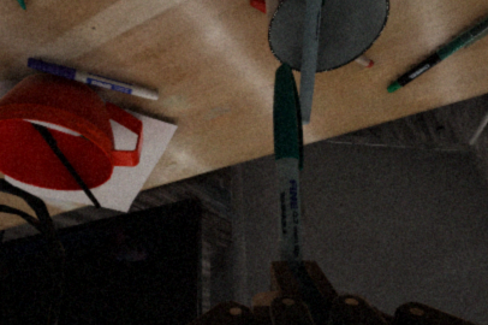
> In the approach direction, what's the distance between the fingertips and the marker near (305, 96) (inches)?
3.9 inches
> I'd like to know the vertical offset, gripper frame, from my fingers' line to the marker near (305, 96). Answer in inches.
Up 3.5 inches
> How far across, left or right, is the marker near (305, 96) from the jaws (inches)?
Right 1.0 inches
